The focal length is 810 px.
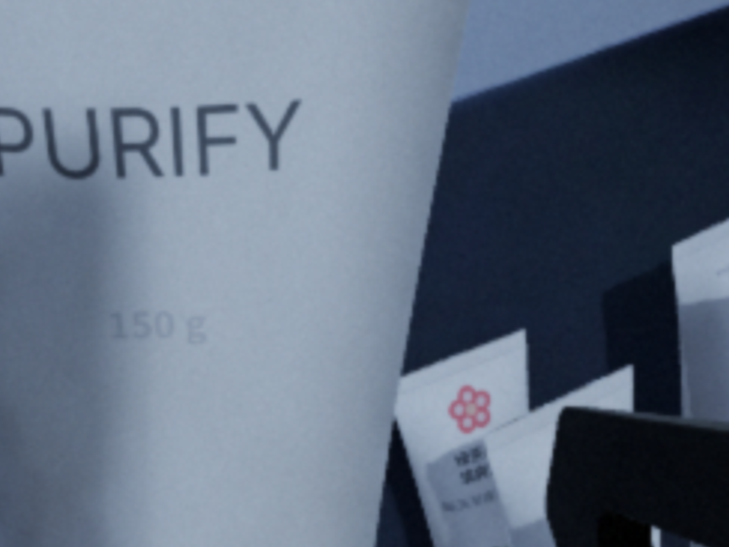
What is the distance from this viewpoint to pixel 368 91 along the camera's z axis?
0.082 m

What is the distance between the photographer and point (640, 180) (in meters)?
0.390

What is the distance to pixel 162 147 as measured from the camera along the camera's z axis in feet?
0.252

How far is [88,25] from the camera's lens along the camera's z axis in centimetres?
7.3

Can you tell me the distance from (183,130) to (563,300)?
320mm

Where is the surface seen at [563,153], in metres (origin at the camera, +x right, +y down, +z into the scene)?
(0.080, -0.047, 0.362)

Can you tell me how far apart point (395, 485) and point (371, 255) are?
0.895ft

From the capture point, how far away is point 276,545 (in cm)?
9.8

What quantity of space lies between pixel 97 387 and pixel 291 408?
0.022 m

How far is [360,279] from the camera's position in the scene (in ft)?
0.293

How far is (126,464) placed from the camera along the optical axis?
0.088m

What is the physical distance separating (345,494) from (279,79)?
2.04 inches

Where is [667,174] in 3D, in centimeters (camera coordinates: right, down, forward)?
(13.4, -4.2, 39.9)

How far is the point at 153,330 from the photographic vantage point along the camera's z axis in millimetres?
83

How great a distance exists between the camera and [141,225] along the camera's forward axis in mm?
79

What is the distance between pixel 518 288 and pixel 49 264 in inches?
11.76

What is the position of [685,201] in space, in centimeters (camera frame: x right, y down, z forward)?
(14.6, -3.0, 40.9)
